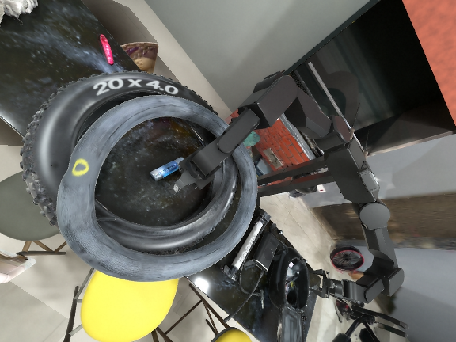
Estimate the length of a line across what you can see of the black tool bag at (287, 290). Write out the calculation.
Actual size ≈ 16.5 cm
Edges: (269, 290), (309, 290)
Size in pixels = 309 - 269 = 40 px
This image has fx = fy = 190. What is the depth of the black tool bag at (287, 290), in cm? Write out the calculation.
Distance = focal length * actual size / size in pixels = 190 * 16.5 / 40 = 78.4 cm
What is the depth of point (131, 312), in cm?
71.9
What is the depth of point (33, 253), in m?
0.74
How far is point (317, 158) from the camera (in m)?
1.03
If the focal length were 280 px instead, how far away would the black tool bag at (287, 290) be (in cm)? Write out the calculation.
Distance = focal length * actual size / size in pixels = 280 * 16.5 / 40 = 115.5 cm
